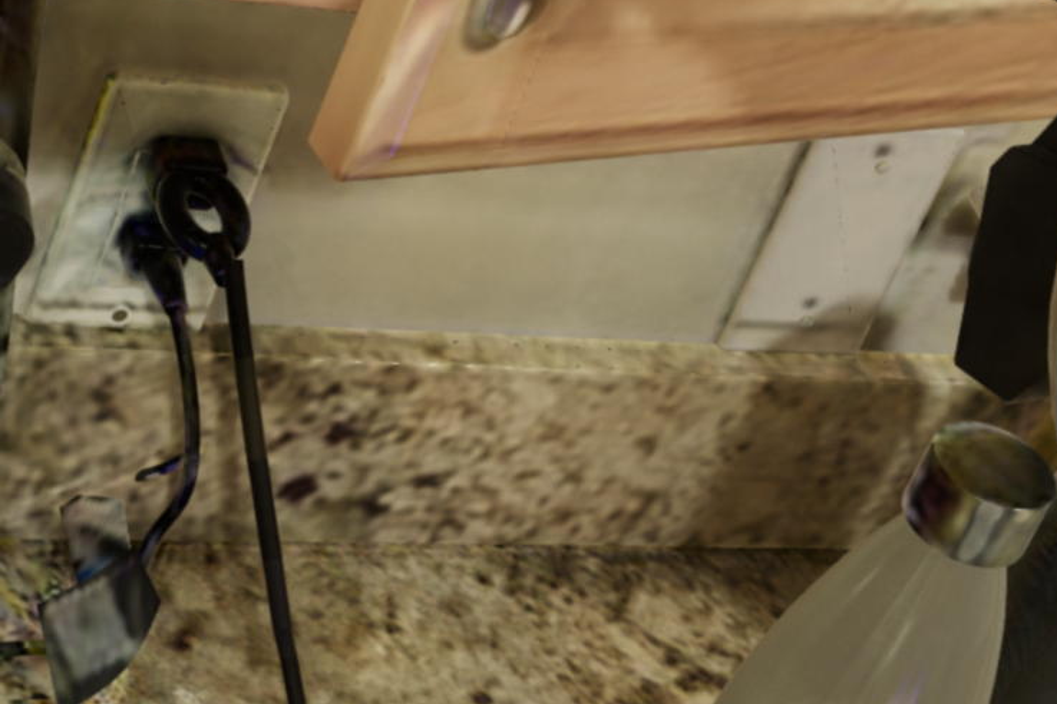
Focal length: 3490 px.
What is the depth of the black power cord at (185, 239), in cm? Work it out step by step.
Actual span ≈ 6.5 cm
Edge pixels: (164, 310), (217, 140)
Span in the image = √((217 - 164)² + (310 - 140)²) = 178 px
Distance from the camera = focal length × actual span / span in the image = 3490 × 6.5 / 178 = 127.4 cm
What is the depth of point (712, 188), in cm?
140.4
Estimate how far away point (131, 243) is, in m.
1.290
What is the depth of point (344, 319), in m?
1.376
